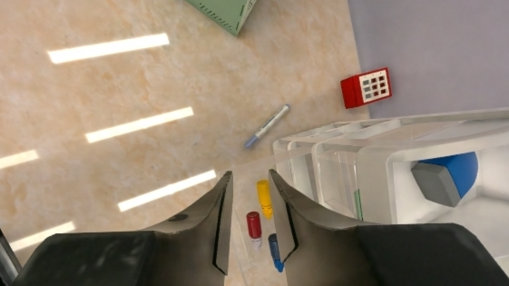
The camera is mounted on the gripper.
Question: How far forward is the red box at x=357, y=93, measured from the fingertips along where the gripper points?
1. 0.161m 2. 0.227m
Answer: 2. 0.227m

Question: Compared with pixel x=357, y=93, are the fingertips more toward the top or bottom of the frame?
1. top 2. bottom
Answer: 2. bottom

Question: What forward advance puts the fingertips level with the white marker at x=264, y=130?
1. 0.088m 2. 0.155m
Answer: 2. 0.155m

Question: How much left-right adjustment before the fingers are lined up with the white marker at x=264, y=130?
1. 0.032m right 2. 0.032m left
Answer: 1. 0.032m right

